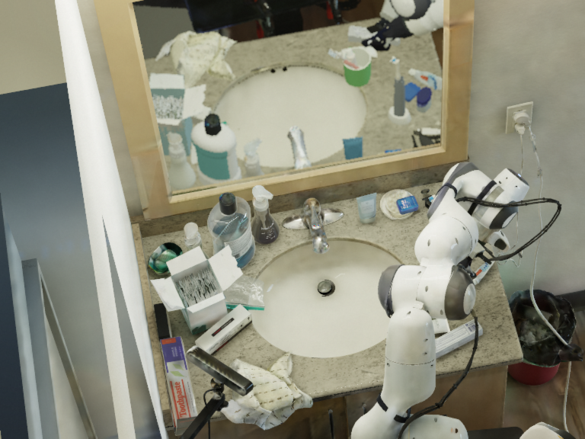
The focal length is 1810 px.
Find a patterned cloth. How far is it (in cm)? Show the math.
Location: (275, 409)
Endpoints: (261, 368), (269, 428)
Apparent size = √((269 - 261)² + (428 - 368)²) = 61 px
Actual size ≈ 14.9 cm
Distance from the camera = focal length × actual size / apparent size = 1810 × 14.9 / 61 = 442.1 cm
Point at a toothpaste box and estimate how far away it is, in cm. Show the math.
Location: (186, 412)
Endpoints: (167, 387), (191, 383)
Apparent size = √((191 - 167)² + (387 - 383)²) = 24 px
Actual size ≈ 6.0 cm
Distance from the camera = focal length × actual size / apparent size = 1810 × 6.0 / 24 = 452.5 cm
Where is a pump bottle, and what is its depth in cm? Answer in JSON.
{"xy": [263, 223], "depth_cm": 463.1}
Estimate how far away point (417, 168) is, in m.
4.684
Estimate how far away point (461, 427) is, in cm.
395.5
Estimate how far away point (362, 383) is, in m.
4.451
